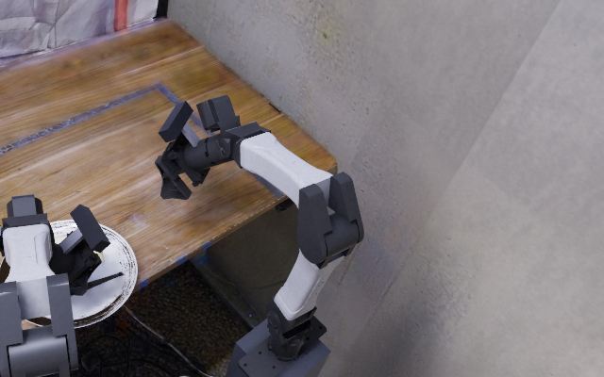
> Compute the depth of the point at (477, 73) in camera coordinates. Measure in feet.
4.3 feet
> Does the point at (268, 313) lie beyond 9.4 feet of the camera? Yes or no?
no
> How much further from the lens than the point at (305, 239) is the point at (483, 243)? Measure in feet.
1.5 feet
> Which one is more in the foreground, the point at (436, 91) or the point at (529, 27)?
the point at (529, 27)
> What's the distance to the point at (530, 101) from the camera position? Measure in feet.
4.1 feet
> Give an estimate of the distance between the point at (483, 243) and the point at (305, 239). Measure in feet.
2.0 feet
